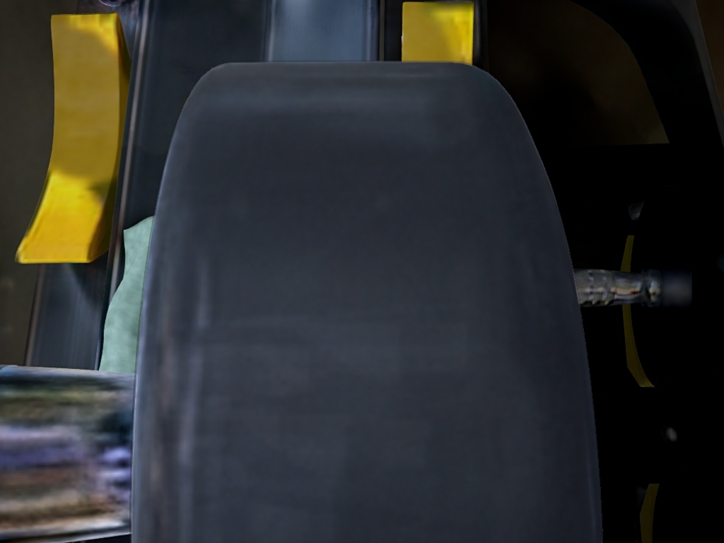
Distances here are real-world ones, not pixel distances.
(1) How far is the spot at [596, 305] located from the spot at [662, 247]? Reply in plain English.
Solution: Close to 0.071m.
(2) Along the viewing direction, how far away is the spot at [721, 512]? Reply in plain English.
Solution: Close to 0.556m.
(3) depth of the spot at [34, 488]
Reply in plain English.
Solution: The spot at [34, 488] sits about 0.122m away.
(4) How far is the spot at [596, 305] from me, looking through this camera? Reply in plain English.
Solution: Roughly 0.679m.
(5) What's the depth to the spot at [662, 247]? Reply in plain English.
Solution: I'd say 0.665m.
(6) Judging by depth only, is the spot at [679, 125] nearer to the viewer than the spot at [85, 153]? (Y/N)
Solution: N
